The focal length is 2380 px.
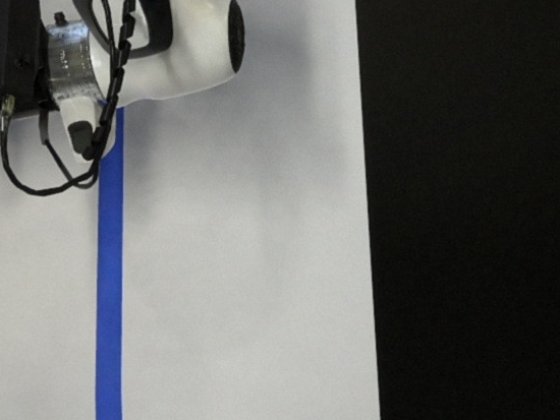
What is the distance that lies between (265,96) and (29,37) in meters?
0.322

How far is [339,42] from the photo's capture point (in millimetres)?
2412

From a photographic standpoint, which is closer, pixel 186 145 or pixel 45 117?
pixel 45 117

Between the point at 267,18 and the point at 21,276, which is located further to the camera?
the point at 267,18

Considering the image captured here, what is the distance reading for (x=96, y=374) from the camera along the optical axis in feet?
7.168

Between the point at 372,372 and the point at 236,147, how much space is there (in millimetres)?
276

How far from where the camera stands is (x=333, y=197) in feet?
7.581

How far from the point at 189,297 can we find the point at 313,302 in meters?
0.116

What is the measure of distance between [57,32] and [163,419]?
0.366 meters

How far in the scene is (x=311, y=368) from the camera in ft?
7.243

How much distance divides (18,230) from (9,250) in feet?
0.079

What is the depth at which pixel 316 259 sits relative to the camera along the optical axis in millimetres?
2271

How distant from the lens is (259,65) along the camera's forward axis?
2387mm

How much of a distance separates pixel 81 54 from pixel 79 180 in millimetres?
167

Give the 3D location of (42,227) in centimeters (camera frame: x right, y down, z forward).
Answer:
(-22.6, 1.6, 226.4)

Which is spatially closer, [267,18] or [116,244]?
[116,244]

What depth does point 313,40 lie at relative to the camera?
2410mm

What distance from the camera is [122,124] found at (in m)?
2.335

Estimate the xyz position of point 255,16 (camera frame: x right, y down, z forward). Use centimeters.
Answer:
(-2.5, -19.7, 242.0)

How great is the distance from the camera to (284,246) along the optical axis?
2.276 meters

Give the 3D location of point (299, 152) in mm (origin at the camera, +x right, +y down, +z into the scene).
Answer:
(20, -57, 2336)
